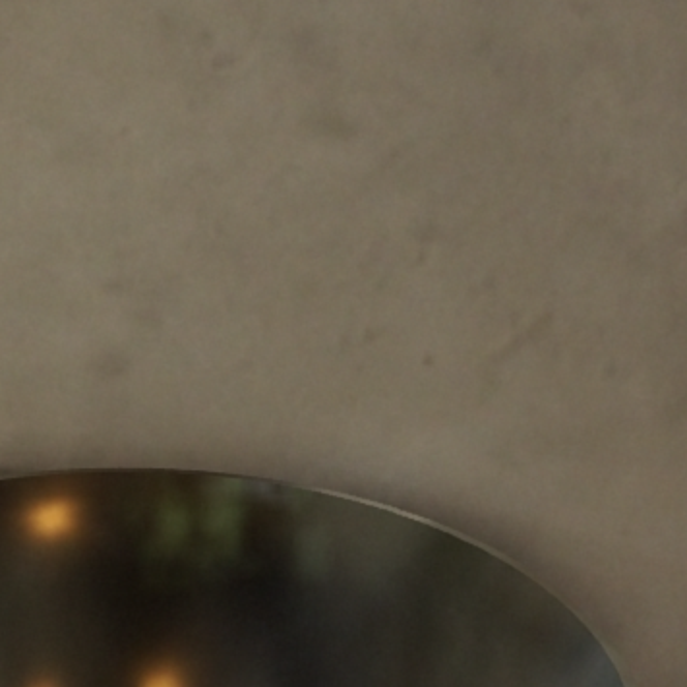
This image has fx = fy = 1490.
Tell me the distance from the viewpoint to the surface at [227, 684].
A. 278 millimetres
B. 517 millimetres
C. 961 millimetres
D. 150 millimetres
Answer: D.
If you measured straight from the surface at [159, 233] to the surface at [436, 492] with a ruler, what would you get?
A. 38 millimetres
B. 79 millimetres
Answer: A.
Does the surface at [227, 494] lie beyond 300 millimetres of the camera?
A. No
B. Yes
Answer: A.
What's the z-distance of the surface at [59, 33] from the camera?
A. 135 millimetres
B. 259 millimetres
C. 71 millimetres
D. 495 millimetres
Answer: A.
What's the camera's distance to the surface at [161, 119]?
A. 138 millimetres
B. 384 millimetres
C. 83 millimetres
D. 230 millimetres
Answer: A.
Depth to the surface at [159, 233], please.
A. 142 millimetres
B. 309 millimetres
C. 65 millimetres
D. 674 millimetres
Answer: A.
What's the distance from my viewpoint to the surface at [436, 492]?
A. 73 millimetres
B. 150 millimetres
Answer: B.
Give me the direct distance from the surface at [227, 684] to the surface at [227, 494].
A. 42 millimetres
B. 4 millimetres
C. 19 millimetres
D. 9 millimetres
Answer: C.
